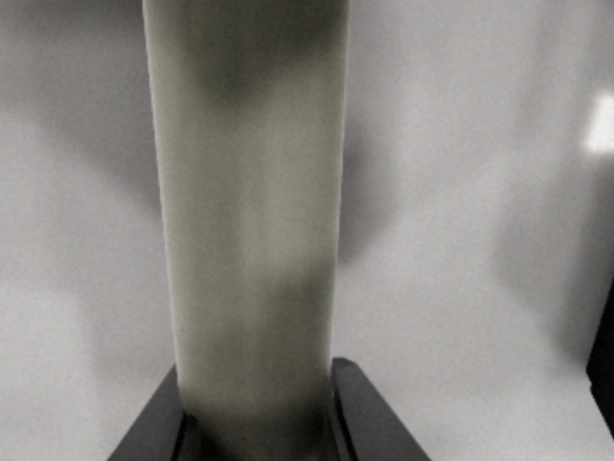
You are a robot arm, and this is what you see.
Would you say the spot at pixel (x=580, y=51) lies more than 7 centimetres from where the camera is? Reply YES or NO.
YES.
Could you tell me how far apart the spot at pixel (x=580, y=51) and the spot at pixel (x=308, y=446) really are? Give it in cm. Don't use digits.
Six centimetres.
When you look at this picture and think about how far things are from the camera, which would you say is nearer, the spot at pixel (x=479, y=414) or the spot at pixel (x=294, y=211)?
The spot at pixel (x=294, y=211).
How far off is the spot at pixel (x=221, y=437) from the spot at pixel (x=479, y=414)? Give it in cm. Don't use digits.
Seven centimetres.
Find the depth of the spot at pixel (x=180, y=171). Give it in cm. Don't use digits.
Seven centimetres.
Say the depth of the spot at pixel (x=221, y=437). Give it in cm. Don't use digits.
Eight centimetres.
